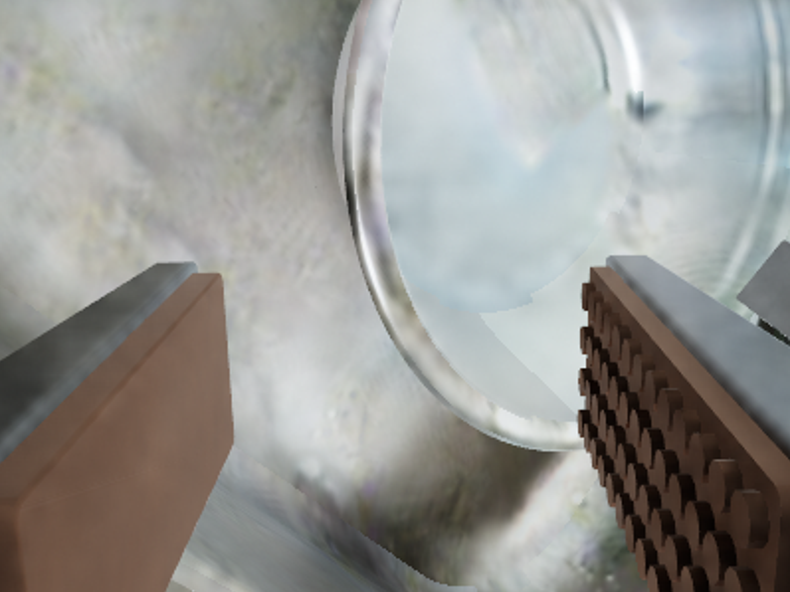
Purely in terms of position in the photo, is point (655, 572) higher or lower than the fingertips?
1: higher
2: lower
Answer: 2
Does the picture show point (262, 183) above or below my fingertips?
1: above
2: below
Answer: 1
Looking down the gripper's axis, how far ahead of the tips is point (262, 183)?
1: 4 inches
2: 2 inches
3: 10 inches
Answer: 3
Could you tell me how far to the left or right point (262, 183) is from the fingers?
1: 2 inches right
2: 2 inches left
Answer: 2
